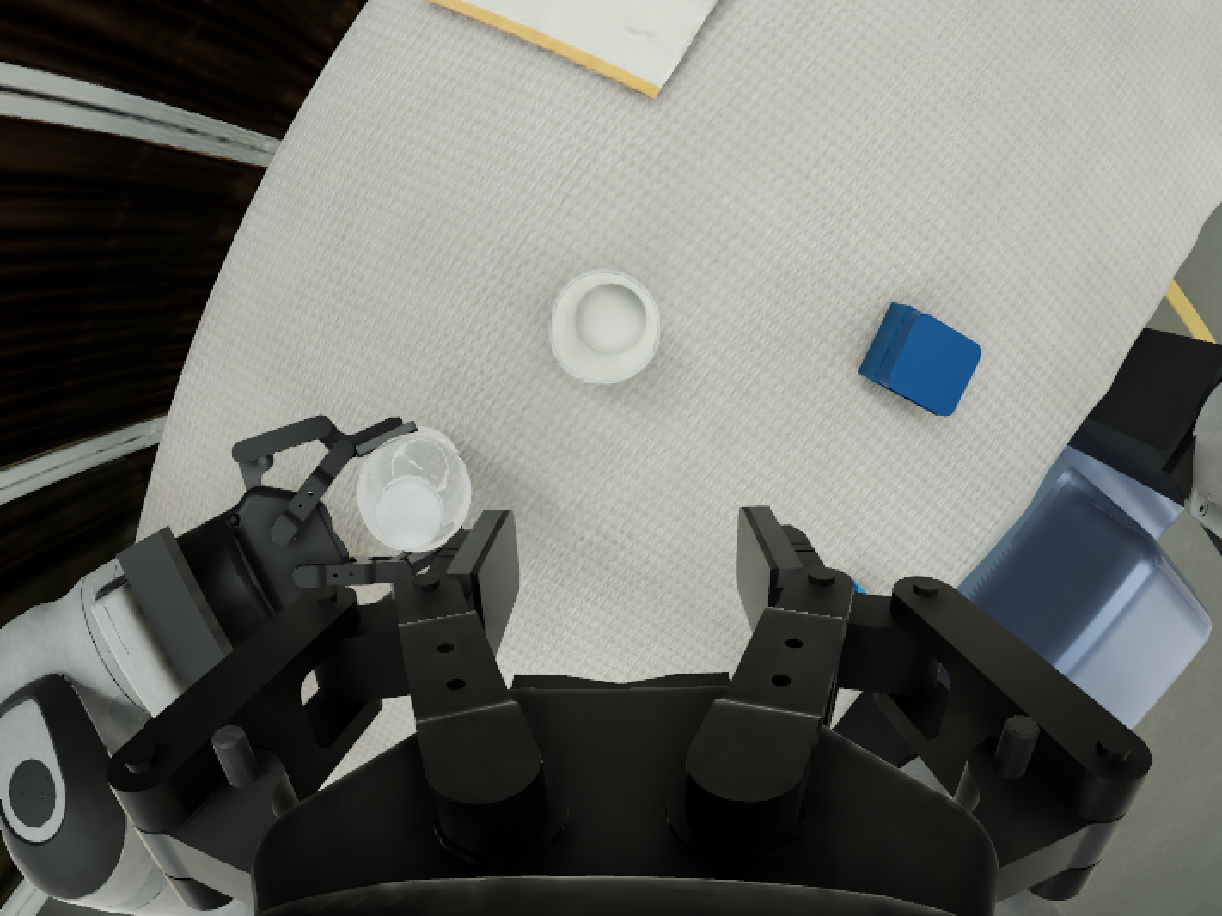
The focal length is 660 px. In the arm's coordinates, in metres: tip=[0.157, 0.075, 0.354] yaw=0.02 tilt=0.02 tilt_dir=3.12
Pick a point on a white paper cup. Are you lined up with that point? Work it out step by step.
White paper cup: pixel (602, 313)
Going straight down, the gripper lands at: (643, 356)
Gap right in the image ≈ -0.029 m
Gap up in the image ≈ 0.033 m
Image right, in the arm's axes = (cos(yaw), sin(yaw)) = (cos(0.02), sin(0.02)) = (1.000, 0.020)
Image up, in the arm's axes = (-sin(yaw), cos(yaw)) = (-0.020, 1.000)
Move = gap right × image right + gap up × image up = -0.029 × (1.000, 0.020) + 0.033 × (-0.020, 1.000) = (-0.030, 0.032) m
Goal = tip + move = (0.157, 0.075) + (-0.030, 0.032) = (0.127, 0.107) m
Distance to move = √((-0.030)² + 0.032²) = 0.044 m
Lined up (within 0.02 m)? 0.044 ≥ 0.02, so no
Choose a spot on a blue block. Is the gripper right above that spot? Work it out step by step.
Blue block: pixel (913, 354)
Going straight down, the gripper lands at: (643, 356)
Gap right in the image ≈ 0.187 m
Gap up in the image ≈ 0.012 m
Image right, in the arm's axes = (cos(yaw), sin(yaw)) = (cos(0.02), sin(0.02)) = (1.000, 0.020)
Image up, in the arm's axes = (-sin(yaw), cos(yaw)) = (-0.020, 1.000)
Move = gap right × image right + gap up × image up = 0.187 × (1.000, 0.020) + 0.012 × (-0.020, 1.000) = (0.187, 0.016) m
Goal = tip + move = (0.157, 0.075) + (0.187, 0.016) = (0.344, 0.091) m
Distance to move = √(0.187² + 0.016²) = 0.188 m
Lined up (within 0.02 m)? 0.188 ≥ 0.02, so no
